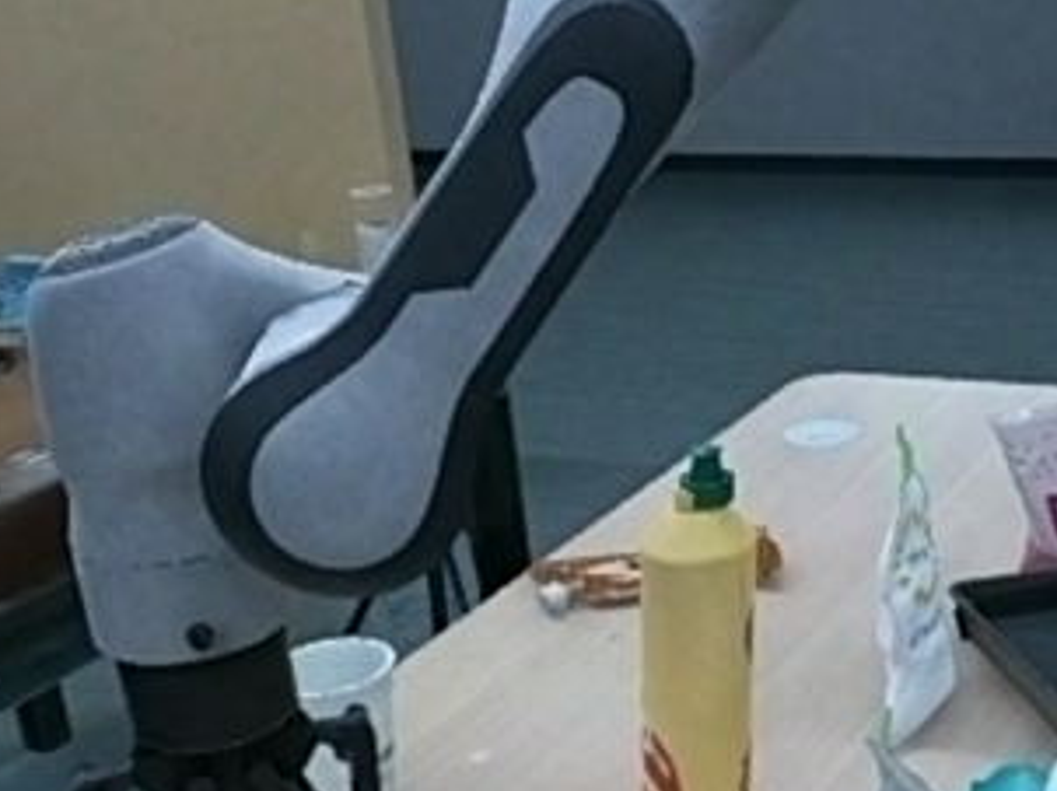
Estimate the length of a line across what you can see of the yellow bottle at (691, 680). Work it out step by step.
True size ≈ 5.9 cm
Edge pixels: (641, 680), (752, 680)
Apparent size = 752 − 641 = 111 px
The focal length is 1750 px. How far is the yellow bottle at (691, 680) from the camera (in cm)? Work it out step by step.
Depth = focal length × true size / apparent size = 1750 × 5.9 / 111 = 93.0 cm
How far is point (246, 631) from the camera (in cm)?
75.9
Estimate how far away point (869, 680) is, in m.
1.174
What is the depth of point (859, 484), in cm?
153.8
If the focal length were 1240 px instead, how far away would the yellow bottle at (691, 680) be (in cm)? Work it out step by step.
Depth = focal length × true size / apparent size = 1240 × 5.9 / 111 = 65.9 cm
